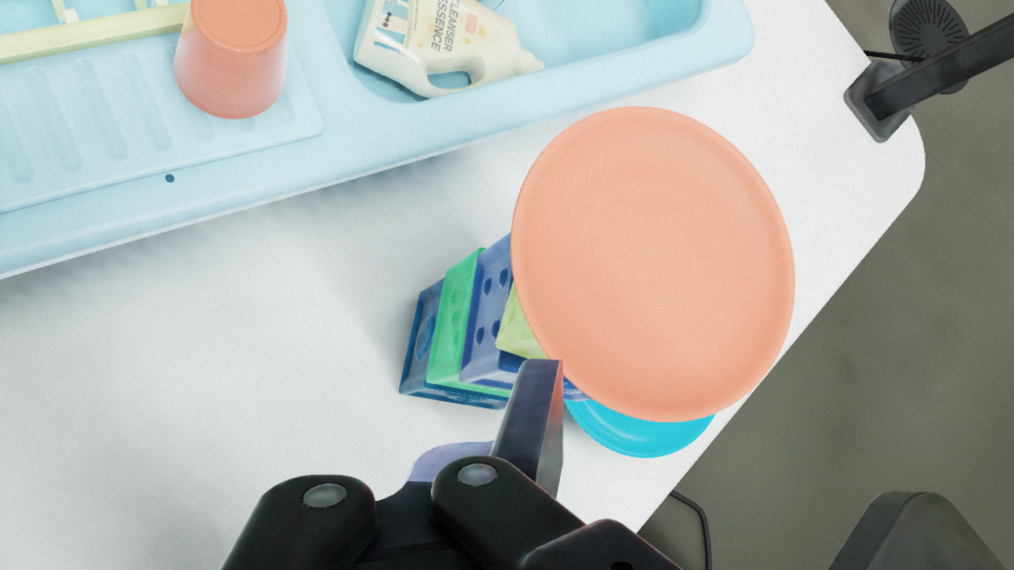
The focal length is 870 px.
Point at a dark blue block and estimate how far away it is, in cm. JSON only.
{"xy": [416, 385], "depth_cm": 40.8}
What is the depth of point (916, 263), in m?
1.515
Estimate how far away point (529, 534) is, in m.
0.099
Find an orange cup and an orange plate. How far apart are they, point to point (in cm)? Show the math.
Orange cup: pixel (218, 80), depth ≈ 31.3 cm
Orange plate: pixel (599, 216), depth ≈ 26.8 cm
Difference in the image plane ≈ 14.5 cm
Depth difference = 31.3 − 26.8 = 4.5 cm
Distance = √(difference in the image plane² + depth difference²) = √(14.5² + 4.5²) = 15.2 cm
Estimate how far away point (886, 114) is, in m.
0.620
